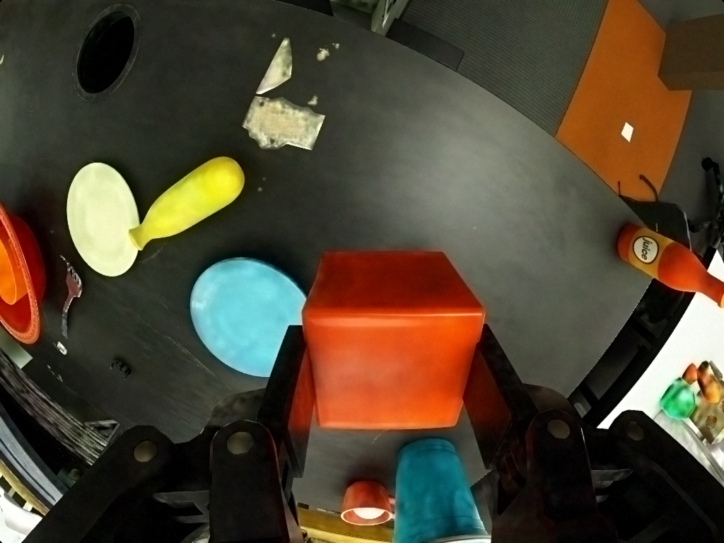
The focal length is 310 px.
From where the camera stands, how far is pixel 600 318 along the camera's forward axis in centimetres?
22.4

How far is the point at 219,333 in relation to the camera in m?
0.22

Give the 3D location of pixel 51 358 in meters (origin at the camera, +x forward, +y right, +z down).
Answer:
(0.266, -0.435, 0.121)

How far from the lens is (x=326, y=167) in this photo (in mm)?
184

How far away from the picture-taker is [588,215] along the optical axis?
7.47 inches

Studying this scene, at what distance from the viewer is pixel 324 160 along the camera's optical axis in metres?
0.18

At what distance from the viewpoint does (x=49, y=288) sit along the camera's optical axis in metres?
0.22

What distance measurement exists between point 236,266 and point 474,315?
166 millimetres

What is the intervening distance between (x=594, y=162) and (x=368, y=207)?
1.11 metres

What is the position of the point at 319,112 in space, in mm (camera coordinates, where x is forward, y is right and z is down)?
(171, -26, -97)

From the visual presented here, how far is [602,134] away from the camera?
2.632ft

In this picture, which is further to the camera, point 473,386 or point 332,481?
point 332,481

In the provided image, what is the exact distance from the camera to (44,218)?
193 millimetres

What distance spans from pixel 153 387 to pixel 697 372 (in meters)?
1.02

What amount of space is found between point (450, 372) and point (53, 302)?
408 mm

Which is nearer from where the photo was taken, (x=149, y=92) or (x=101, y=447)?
(x=149, y=92)
